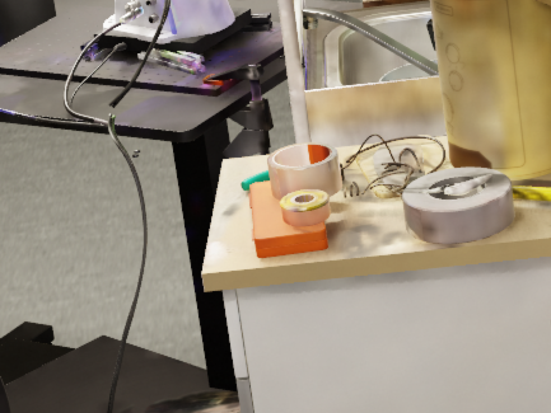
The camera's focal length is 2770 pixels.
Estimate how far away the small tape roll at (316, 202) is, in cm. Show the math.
Real size ≈ 6.2 cm
Edge pixels: (281, 207), (329, 207)
Size in pixels = 329 - 281 = 48 px
Distance = focal length × real size / size in pixels = 2770 × 6.2 / 48 = 357.8 cm
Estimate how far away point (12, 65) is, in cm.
462.7
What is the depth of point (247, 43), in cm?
459.4
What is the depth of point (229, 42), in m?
4.61
